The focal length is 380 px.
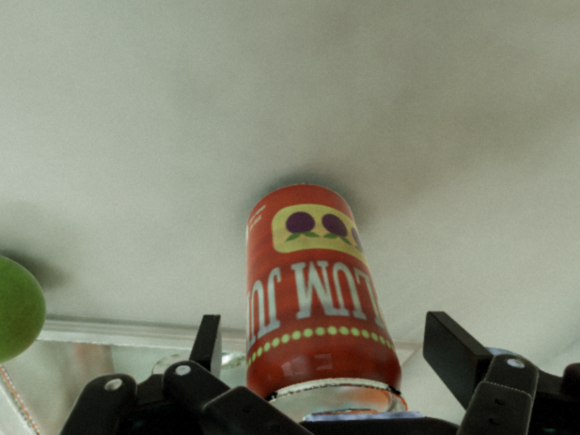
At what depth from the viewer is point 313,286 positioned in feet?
0.447

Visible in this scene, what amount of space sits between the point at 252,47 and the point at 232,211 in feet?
0.269

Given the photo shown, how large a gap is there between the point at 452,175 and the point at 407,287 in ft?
0.290

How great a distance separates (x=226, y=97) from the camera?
158mm

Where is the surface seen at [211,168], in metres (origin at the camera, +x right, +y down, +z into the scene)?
(-0.038, -0.023, 0.180)

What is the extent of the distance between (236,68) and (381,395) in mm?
131

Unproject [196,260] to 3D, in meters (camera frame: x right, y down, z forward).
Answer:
(-0.056, 0.026, 0.220)

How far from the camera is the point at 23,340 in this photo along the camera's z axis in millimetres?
187

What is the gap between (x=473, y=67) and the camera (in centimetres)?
16.1

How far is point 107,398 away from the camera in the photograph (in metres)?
0.092

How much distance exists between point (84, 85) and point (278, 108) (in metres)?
0.079

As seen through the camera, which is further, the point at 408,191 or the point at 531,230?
the point at 531,230

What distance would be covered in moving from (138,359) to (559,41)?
52.8 centimetres

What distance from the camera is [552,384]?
0.374 feet

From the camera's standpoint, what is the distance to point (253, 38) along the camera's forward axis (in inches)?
5.70

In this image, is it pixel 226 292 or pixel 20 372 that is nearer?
pixel 226 292

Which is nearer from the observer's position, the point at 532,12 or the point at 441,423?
the point at 441,423

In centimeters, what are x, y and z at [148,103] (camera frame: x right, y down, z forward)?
(-5.9, -4.7, 15.7)

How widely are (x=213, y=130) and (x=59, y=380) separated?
41.3 centimetres

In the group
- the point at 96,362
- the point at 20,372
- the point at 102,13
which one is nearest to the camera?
the point at 102,13

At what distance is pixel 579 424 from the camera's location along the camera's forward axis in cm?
10.9

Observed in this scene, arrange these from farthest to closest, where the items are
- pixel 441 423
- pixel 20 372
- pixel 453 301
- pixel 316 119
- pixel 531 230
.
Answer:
pixel 20 372 → pixel 453 301 → pixel 531 230 → pixel 316 119 → pixel 441 423

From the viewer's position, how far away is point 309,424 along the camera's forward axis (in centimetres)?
9.0
